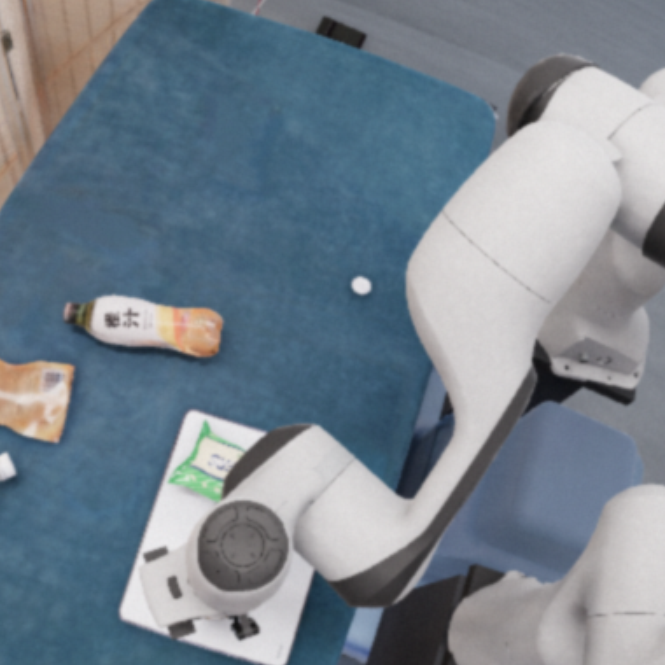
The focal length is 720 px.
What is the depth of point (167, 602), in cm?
64.9
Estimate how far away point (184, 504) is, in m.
0.91
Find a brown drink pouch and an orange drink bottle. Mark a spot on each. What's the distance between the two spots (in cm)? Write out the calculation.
Brown drink pouch: pixel (18, 396), depth ≈ 91.6 cm
Orange drink bottle: pixel (104, 314), depth ≈ 92.5 cm
Gap across the image ≈ 15.8 cm
Depth gap = 92.5 − 91.6 = 0.9 cm
Distance = √(gap across the image² + depth gap²) = √(15.8² + 0.9²) = 15.8 cm
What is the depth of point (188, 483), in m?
0.89
